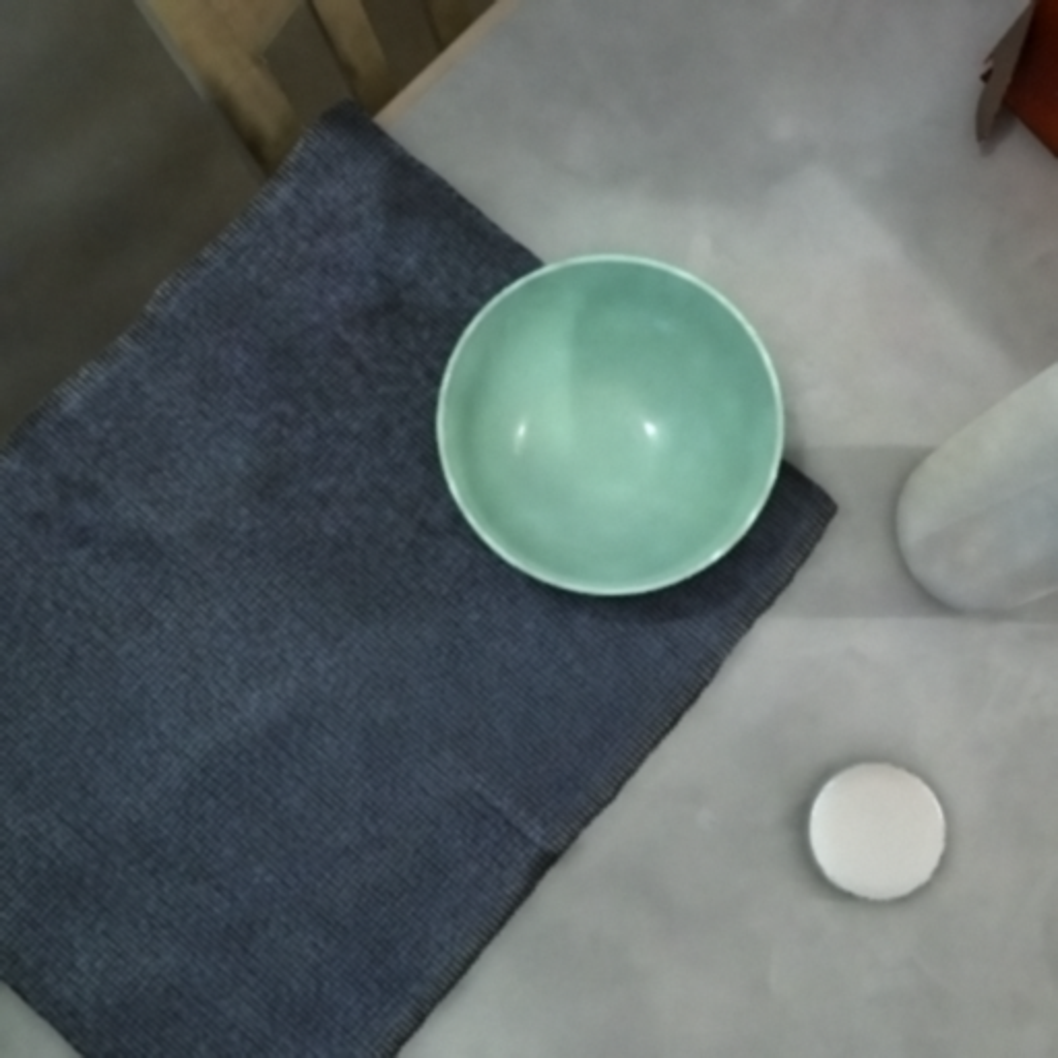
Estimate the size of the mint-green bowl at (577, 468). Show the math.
Physical size ≈ 15.1 cm
Edges: (487, 302), (731, 546)
Apparent size = √((731 - 487)² + (546 - 302)²) = 345 px
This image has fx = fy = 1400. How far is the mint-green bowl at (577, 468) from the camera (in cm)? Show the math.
Distance = focal length × physical size / apparent size = 1400 × 15.1 / 345 = 61.3 cm
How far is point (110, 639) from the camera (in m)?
0.668
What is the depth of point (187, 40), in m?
0.622
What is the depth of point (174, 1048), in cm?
64.3
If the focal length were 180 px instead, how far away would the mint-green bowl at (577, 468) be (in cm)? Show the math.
Distance = focal length × physical size / apparent size = 180 × 15.1 / 345 = 7.9 cm
